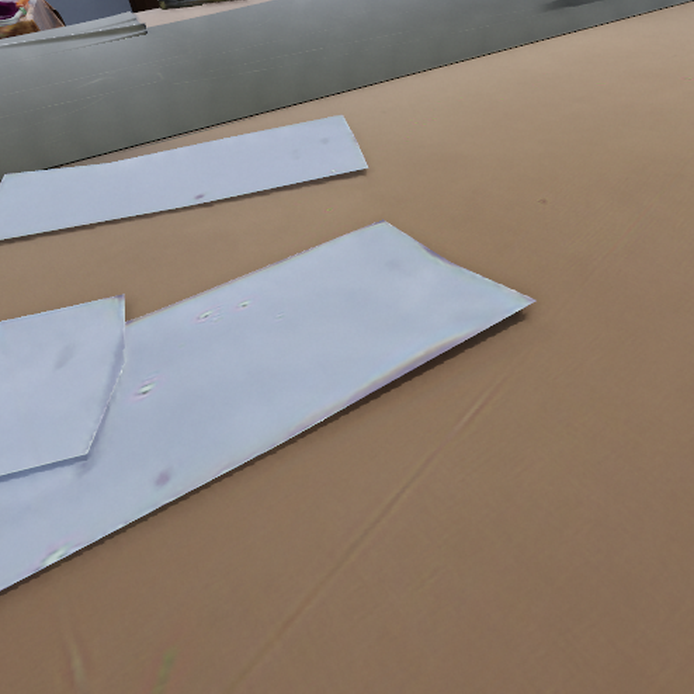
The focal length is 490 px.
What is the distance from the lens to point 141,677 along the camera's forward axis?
0.458ft

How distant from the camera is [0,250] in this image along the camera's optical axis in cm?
33.7

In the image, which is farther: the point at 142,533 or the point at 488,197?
the point at 488,197

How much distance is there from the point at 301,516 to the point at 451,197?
0.778ft

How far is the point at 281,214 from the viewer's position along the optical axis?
333 mm

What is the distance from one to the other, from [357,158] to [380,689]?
0.34m

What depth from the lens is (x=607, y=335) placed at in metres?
0.22

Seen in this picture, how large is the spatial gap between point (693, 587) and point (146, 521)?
0.17m

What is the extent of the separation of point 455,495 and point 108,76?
2.477 ft

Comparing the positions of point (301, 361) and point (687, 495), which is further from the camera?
point (301, 361)

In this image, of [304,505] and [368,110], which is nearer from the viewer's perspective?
[304,505]

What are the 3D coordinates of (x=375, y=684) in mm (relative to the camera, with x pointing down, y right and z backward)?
(91, 8, -133)

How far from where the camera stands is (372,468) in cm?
18.2

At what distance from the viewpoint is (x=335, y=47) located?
656 millimetres

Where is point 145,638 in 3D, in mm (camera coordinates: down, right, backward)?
(88, -61, -147)

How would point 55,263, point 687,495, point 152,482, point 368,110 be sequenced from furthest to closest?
point 368,110, point 55,263, point 152,482, point 687,495

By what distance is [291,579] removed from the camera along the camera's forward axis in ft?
0.51

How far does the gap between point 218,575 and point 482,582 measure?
0.08m

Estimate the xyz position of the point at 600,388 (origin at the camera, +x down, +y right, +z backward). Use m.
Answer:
(0.017, 0.102, -0.198)

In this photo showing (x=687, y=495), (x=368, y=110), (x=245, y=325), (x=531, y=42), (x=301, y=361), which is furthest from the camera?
(x=531, y=42)

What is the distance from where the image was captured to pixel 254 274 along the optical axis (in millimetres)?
277

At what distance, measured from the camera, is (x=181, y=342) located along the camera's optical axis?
24.1 cm

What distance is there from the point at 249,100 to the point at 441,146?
9.85 inches
